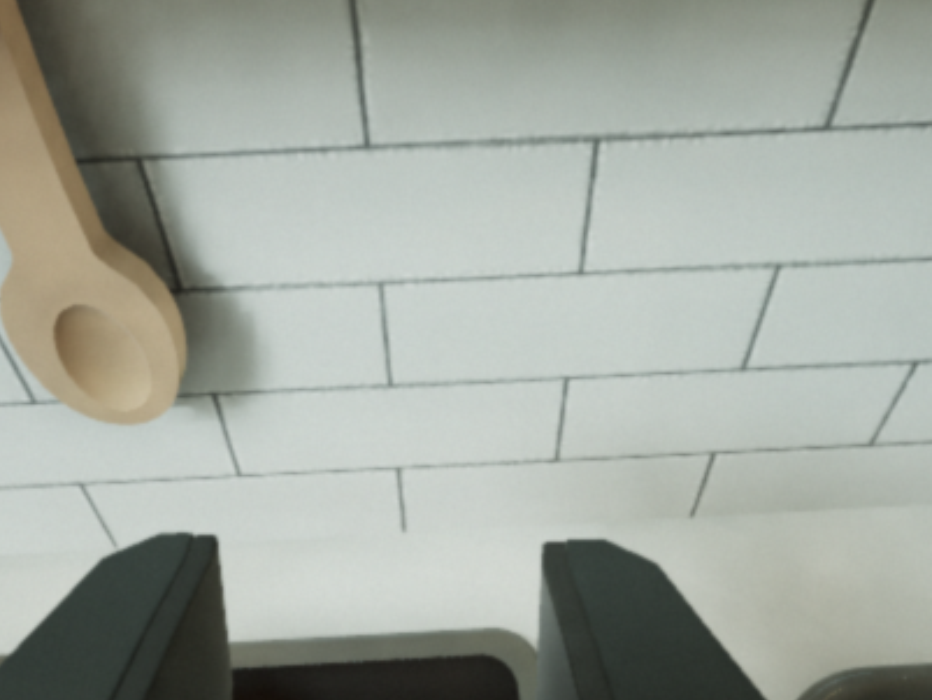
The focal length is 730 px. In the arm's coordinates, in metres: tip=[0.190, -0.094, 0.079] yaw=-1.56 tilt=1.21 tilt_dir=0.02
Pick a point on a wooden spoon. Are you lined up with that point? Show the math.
Wooden spoon: pixel (52, 303)
Spot straight below the gripper: below the image
Offset right in the image ≈ -0.075 m
Offset up in the image ≈ 0.076 m
Image right, in the arm's axes = (cos(yaw), sin(yaw)) = (cos(-1.56), sin(-1.56)) = (0.011, -1.000)
Image up, in the arm's axes = (-sin(yaw), cos(yaw)) = (1.000, 0.011)
Move = offset right * image right + offset up * image up = -0.075 * (0.011, -1.000) + 0.076 * (1.000, 0.011) = (0.075, 0.076) m
Goal = tip + move = (0.190, -0.094) + (0.075, 0.076) = (0.265, -0.018) m
Length of the move = sqrt(0.075^2 + 0.076^2) = 0.107 m
Lined up (within 0.02 m)? 0.107 >= 0.02, so no
